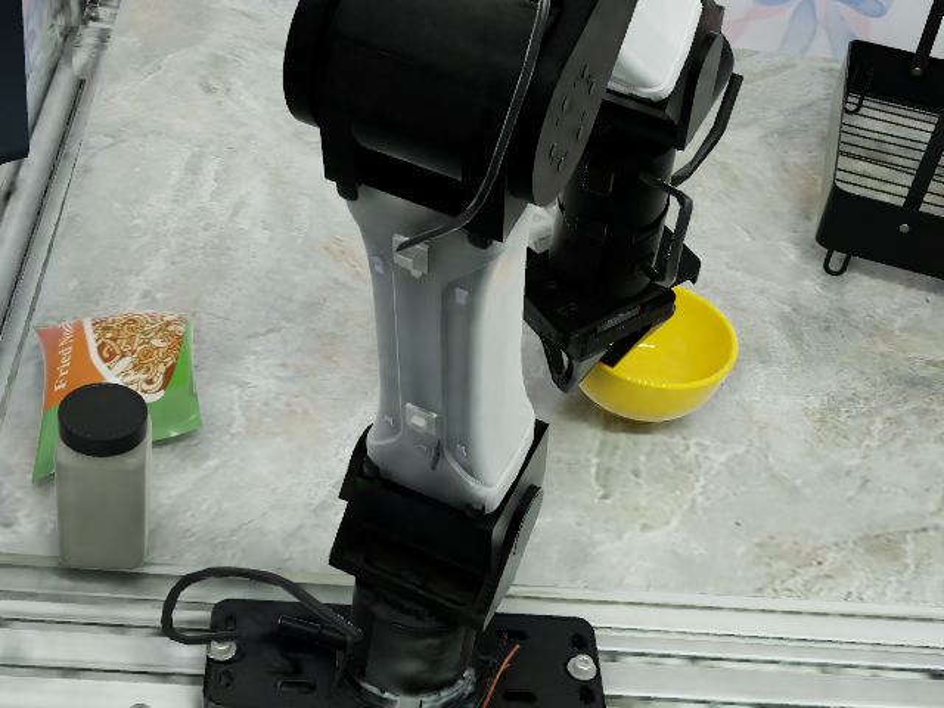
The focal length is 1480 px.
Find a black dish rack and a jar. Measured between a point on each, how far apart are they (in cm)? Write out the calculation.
Black dish rack: pixel (851, 233), depth ~ 109.7 cm
Jar: pixel (115, 500), depth ~ 76.3 cm
Gap in the image plane ~ 49.3 cm
Depth gap = 109.7 - 76.3 = 33.4 cm
Distance = sqrt(gap in the image plane**2 + depth gap**2) = sqrt(49.3**2 + 33.4**2) = 59.5 cm
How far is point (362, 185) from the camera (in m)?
0.508
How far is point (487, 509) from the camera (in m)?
0.649
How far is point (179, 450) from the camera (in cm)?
87.7
